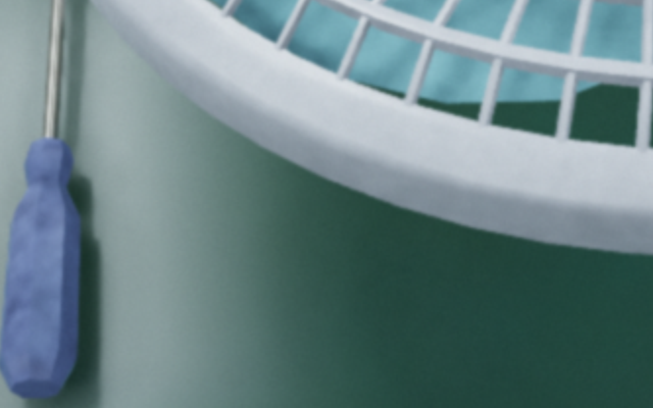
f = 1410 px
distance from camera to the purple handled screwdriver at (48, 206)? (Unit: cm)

30.6

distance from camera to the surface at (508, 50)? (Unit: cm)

18.8

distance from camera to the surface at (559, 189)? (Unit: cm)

18.4

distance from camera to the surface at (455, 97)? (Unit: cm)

20.4

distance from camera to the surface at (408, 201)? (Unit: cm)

19.4

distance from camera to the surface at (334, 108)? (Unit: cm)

19.4

